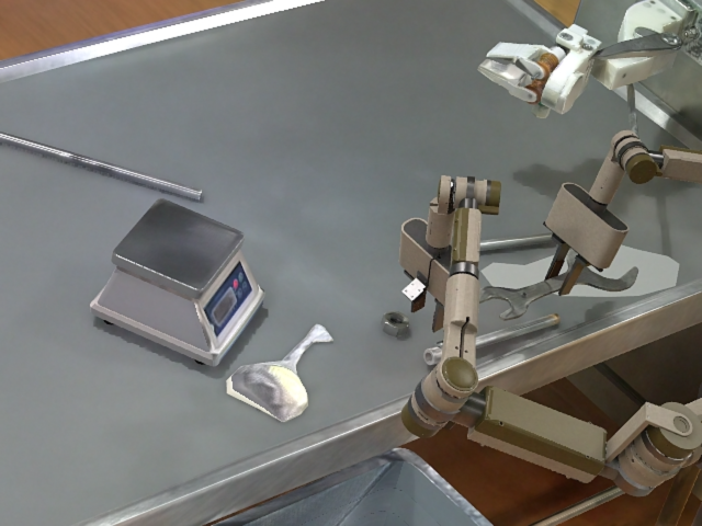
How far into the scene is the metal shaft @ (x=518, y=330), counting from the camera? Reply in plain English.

Roughly 4.47 metres from the viewpoint.

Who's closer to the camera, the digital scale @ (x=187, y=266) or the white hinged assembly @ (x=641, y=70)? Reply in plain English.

Closer: the digital scale

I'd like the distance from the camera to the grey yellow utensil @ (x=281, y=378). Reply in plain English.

4.20 metres or so.

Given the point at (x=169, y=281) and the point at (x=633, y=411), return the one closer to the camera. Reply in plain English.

Should be the point at (x=169, y=281).

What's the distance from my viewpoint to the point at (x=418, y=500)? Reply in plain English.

Estimated at 4.30 metres.

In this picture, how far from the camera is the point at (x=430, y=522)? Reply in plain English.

Roughly 4.29 metres from the viewpoint.

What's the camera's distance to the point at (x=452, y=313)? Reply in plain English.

Approximately 3.79 metres.

